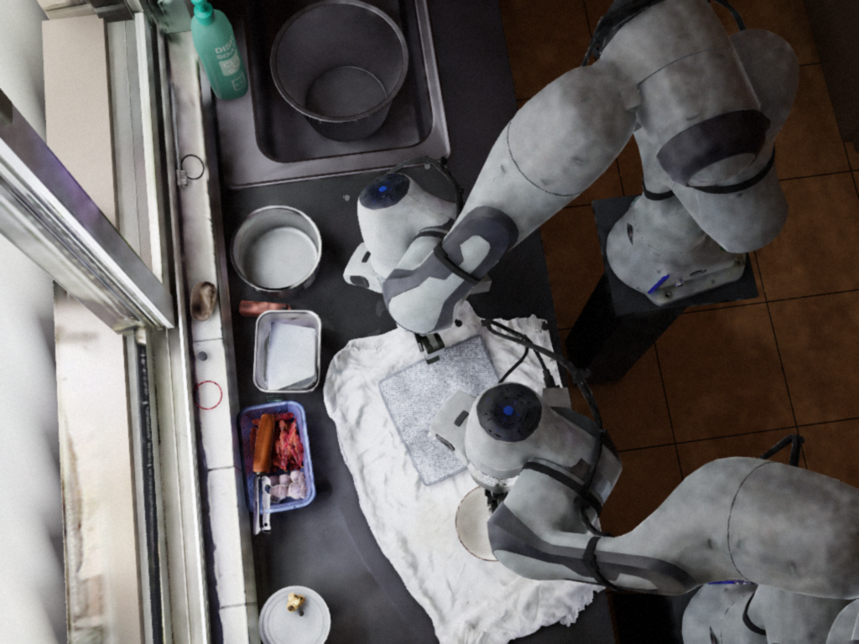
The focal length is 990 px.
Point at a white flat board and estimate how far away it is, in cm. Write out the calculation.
Position in the image: (282, 364)
Edge pixels: (268, 355), (315, 359)
Apparent size = sqrt((315 - 268)**2 + (359 - 355)**2) = 47 px
True size ~ 7.2 cm
Distance from the camera = focal length * true size / apparent size = 990 * 7.2 / 47 = 151.7 cm
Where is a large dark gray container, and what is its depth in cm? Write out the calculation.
Position in the image: (312, 52)
Edge pixels: (293, 14), (389, 109)
Apparent size = sqrt((389 - 293)**2 + (109 - 14)**2) = 135 px
True size ~ 23.5 cm
Distance from the camera = focal length * true size / apparent size = 990 * 23.5 / 135 = 172.3 cm
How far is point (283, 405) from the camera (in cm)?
148.3
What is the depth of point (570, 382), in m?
2.368
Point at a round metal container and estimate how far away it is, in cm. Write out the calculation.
Position in the image: (269, 257)
Edge pixels: (275, 204), (275, 297)
Apparent size = 297 - 204 = 93 px
True size ~ 14.6 cm
Distance from the camera = focal length * true size / apparent size = 990 * 14.6 / 93 = 155.4 cm
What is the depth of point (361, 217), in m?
1.257
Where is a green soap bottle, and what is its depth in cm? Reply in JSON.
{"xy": [230, 78], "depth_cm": 160.4}
